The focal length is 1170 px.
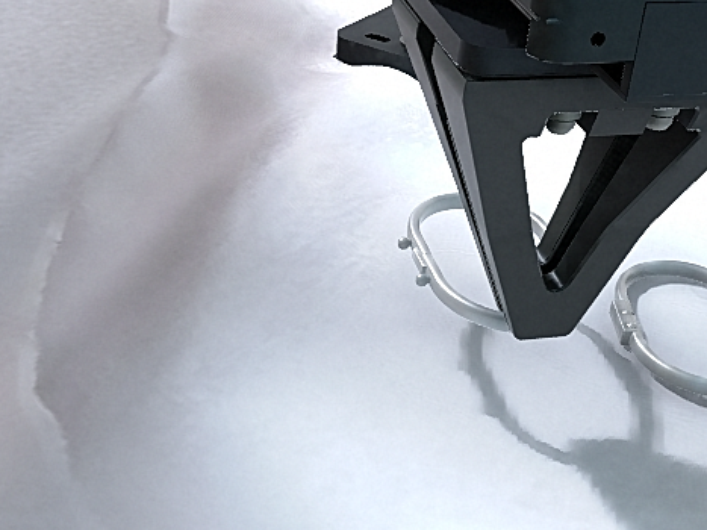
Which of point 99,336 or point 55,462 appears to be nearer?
point 55,462

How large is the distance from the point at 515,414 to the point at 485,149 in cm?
8.6

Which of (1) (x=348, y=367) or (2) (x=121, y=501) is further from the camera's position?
(1) (x=348, y=367)

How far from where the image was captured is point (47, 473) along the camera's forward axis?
9.87 inches

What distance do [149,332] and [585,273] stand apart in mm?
111

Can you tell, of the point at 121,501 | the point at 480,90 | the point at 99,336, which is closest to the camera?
the point at 480,90

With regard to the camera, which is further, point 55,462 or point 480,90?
point 55,462

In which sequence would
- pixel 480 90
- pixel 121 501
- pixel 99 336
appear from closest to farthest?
pixel 480 90 → pixel 121 501 → pixel 99 336

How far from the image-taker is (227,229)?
1.126 ft

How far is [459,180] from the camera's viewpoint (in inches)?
10.05

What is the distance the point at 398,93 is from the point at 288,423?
191 mm

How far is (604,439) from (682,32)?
12.4 cm

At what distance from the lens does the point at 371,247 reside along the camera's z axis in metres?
0.35

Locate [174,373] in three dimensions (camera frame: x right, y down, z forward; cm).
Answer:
(-4.4, 2.6, 28.7)

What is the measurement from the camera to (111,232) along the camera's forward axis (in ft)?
1.13

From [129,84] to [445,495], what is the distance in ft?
0.76

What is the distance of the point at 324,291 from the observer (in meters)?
0.32

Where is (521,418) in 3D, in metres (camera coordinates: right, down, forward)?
(0.041, 0.037, 0.283)

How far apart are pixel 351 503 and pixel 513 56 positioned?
0.341 ft

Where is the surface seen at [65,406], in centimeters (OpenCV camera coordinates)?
(-6.5, 3.2, 26.8)

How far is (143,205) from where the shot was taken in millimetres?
359

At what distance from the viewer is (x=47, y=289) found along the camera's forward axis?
0.32 meters

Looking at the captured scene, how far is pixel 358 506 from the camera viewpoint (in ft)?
0.83
